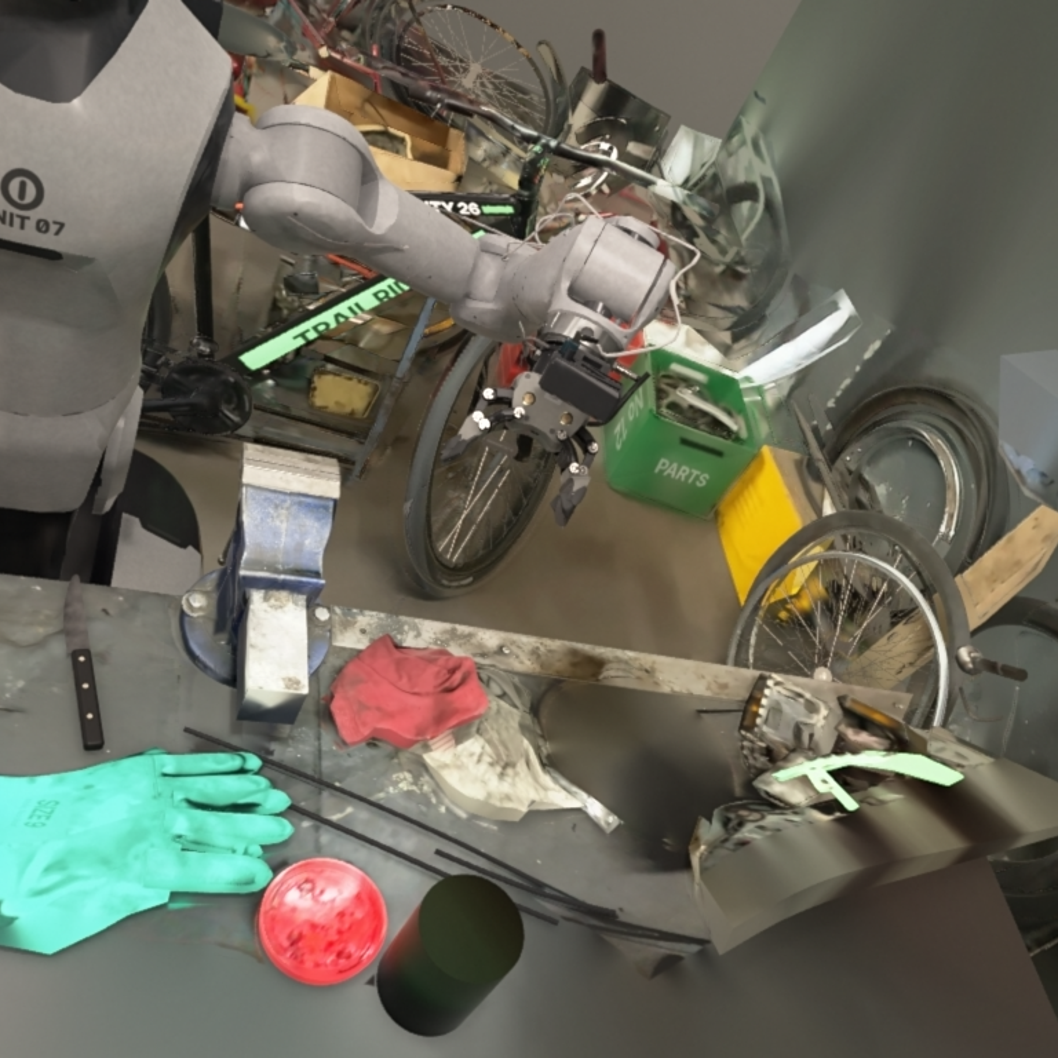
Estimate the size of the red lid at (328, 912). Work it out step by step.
Actual span ≈ 10.9 cm
Edge pixels: (276, 965), (366, 876)
Span in the image = √((366 - 276)² + (965 - 876)²) = 127 px
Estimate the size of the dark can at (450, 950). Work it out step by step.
Actual span ≈ 14.0 cm
Edge pixels: (391, 1017), (505, 891)
Span in the image = √((505 - 391)² + (1017 - 891)²) = 170 px
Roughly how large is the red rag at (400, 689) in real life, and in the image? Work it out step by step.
Actual span ≈ 14.6 cm
Edge pixels: (333, 715), (473, 662)
Span in the image = √((473 - 333)² + (715 - 662)²) = 150 px
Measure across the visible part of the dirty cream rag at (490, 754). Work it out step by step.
Actual span ≈ 10.9 cm
Edge pixels: (436, 780), (535, 734)
Span in the image = √((535 - 436)² + (780 - 734)²) = 109 px
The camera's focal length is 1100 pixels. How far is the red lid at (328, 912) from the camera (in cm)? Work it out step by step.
Distance from the camera = focal length × actual span / span in the image = 1100 × 10.9 / 127 = 94.4 cm
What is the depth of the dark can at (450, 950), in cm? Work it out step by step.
Distance from the camera = focal length × actual span / span in the image = 1100 × 14.0 / 170 = 90.6 cm
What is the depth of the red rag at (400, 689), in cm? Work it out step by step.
Distance from the camera = focal length × actual span / span in the image = 1100 × 14.6 / 150 = 107.1 cm
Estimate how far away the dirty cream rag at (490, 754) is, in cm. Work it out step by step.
Distance from the camera = focal length × actual span / span in the image = 1100 × 10.9 / 109 = 110.0 cm
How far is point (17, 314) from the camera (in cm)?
112.5
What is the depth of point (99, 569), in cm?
181.9
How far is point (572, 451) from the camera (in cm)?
100.0
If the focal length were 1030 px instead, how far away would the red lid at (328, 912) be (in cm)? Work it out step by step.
Distance from the camera = focal length × actual span / span in the image = 1030 × 10.9 / 127 = 88.4 cm
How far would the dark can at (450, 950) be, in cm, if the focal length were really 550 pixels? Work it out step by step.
Distance from the camera = focal length × actual span / span in the image = 550 × 14.0 / 170 = 45.3 cm
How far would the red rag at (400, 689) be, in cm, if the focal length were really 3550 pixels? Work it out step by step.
Distance from the camera = focal length × actual span / span in the image = 3550 × 14.6 / 150 = 345.5 cm
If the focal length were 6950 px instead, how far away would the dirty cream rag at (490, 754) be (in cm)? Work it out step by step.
Distance from the camera = focal length × actual span / span in the image = 6950 × 10.9 / 109 = 695.0 cm
